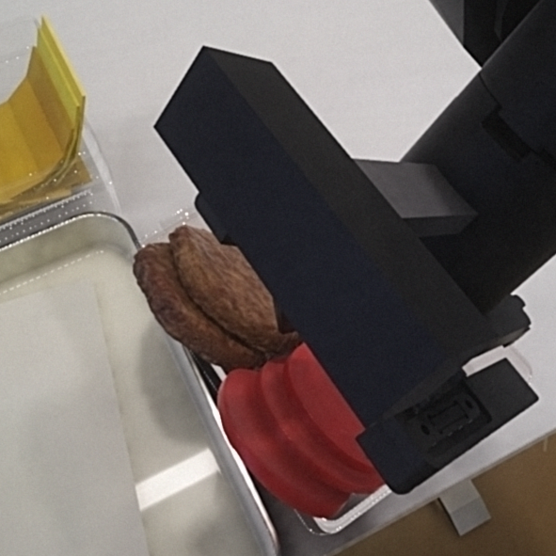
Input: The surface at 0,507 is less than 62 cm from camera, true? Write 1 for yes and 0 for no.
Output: 1
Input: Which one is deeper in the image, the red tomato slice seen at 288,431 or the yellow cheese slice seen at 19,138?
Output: the yellow cheese slice
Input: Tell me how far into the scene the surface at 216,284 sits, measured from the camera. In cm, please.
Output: approx. 35.2 cm
